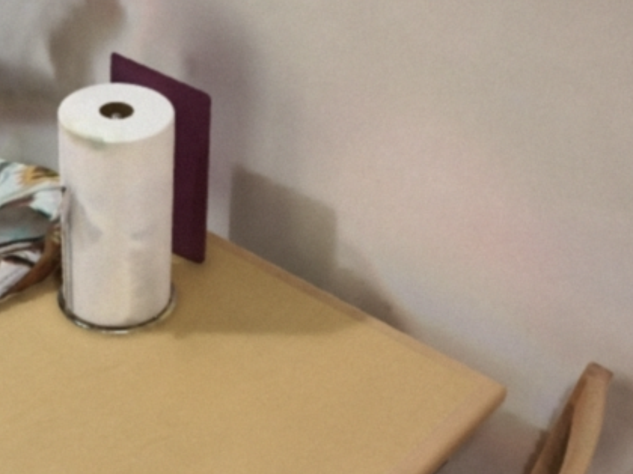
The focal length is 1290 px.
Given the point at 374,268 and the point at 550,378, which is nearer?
the point at 550,378

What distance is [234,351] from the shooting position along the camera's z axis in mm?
1650

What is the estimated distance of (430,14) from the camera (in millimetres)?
1546

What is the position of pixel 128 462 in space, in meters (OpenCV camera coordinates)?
(-0.214, 0.258, 1.477)

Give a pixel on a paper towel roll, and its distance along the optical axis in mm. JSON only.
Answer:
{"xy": [122, 247], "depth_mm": 1586}

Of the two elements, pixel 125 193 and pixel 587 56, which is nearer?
pixel 587 56

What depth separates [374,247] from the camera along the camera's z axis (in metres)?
1.77

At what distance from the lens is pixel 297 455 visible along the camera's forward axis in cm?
151.0

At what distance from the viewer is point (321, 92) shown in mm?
1710

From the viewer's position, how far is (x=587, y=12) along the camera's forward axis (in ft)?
4.64

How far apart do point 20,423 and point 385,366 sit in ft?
1.51

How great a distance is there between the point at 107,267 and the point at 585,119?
0.60 m

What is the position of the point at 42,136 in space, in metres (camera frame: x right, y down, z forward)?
(-0.458, -0.169, 2.147)

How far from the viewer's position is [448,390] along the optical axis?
1624 millimetres

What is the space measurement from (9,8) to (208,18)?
17.45 inches

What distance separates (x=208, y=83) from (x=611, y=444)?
29.10 inches

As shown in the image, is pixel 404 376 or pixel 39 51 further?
pixel 39 51

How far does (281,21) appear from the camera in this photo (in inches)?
66.99
